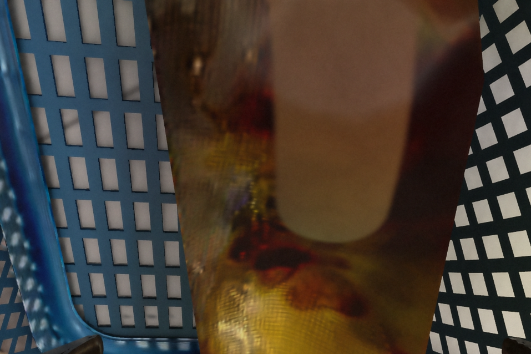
1. Test item: indicate whether the point at (92, 178) is located left or right of the gripper.
From what I can see, left.
2. side-to-side offset of the point at (177, 302) from fingertips
(in cm) A rough figure will do.
8 cm left to line up with the point at (177, 302).
3. How much more must the gripper move forward for its fingers to be level with the point at (92, 178) (cm)? A rough figure will do.
Approx. 14 cm.
4. Along the direction of approach, how far does the point at (177, 302) lie ahead of the tips (cm)? A rough figure will do.
Roughly 18 cm.
5. Please tell me if, in the camera image, the end effector must shift up or down to be aimed at the point at (92, 178).
Shift up, then it points at the point at (92, 178).
